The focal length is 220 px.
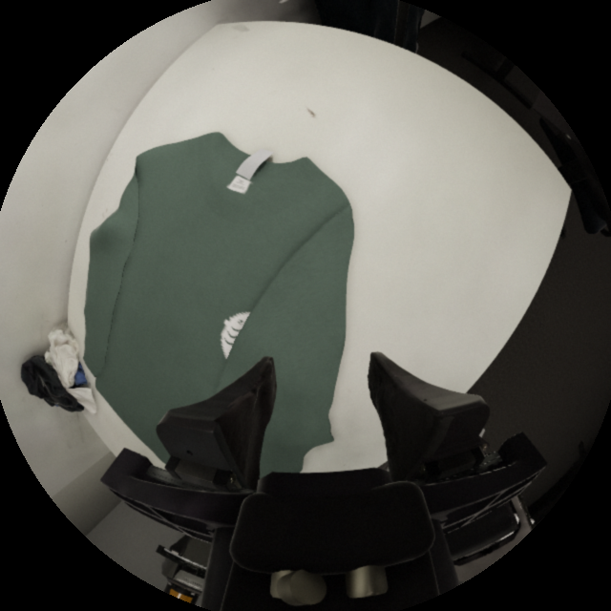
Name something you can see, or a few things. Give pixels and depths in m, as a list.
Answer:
- black crumpled garment (77, 407): 0.404 m
- white crumpled garment (67, 350): 0.350 m

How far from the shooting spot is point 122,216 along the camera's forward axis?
0.251 meters

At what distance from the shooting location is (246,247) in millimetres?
232

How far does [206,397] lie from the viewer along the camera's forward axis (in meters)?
0.281

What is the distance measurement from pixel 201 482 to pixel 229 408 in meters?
0.027

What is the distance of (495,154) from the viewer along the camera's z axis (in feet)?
0.506

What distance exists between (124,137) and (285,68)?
0.360 metres

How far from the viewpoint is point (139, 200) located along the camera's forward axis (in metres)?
0.251

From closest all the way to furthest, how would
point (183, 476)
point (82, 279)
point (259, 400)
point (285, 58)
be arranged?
point (183, 476) < point (259, 400) < point (285, 58) < point (82, 279)

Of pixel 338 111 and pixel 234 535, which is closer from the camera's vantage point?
pixel 234 535

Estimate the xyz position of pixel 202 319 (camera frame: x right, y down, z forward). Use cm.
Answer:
(-13.1, 1.8, 26.1)

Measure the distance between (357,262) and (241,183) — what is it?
159 mm

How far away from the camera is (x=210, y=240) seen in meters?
0.241

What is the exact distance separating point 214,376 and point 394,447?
0.265 meters

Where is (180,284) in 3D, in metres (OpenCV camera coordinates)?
(-0.166, -0.027, 0.260)

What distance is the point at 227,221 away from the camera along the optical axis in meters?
0.232

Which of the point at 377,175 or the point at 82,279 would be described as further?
the point at 82,279

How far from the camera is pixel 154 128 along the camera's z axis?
236 mm
